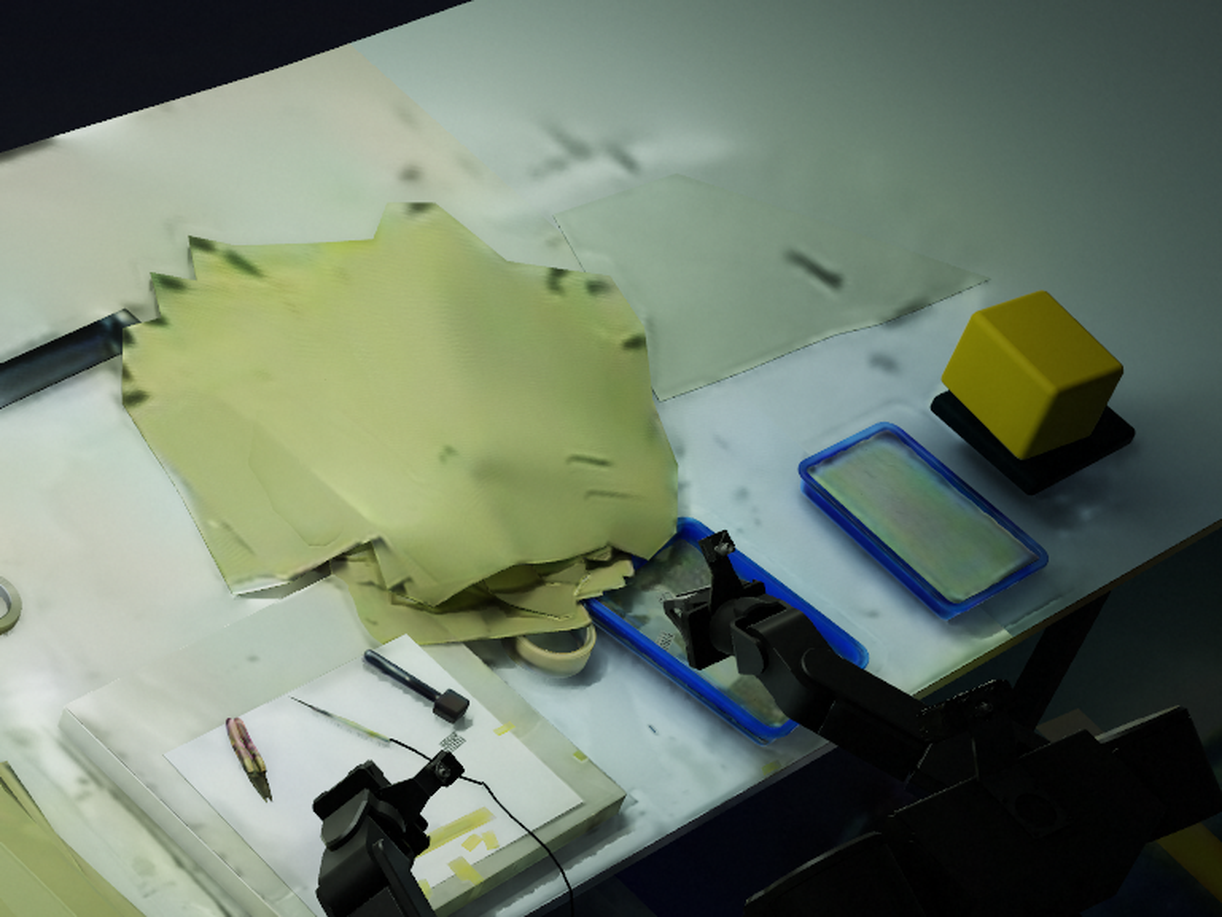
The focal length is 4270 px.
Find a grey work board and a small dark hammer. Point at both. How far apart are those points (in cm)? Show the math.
Grey work board: at (129, 715), depth ~ 424.3 cm
Small dark hammer: at (444, 702), depth ~ 437.0 cm
Gap in the image plane ~ 30.8 cm
Depth gap = 437.0 - 424.3 = 12.7 cm
Distance = sqrt(gap in the image plane**2 + depth gap**2) = sqrt(30.8**2 + 12.7**2) = 33.3 cm
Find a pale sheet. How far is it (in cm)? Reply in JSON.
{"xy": [707, 287], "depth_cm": 510.6}
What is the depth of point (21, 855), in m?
4.077
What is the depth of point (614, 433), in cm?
478.0
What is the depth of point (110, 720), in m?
4.229
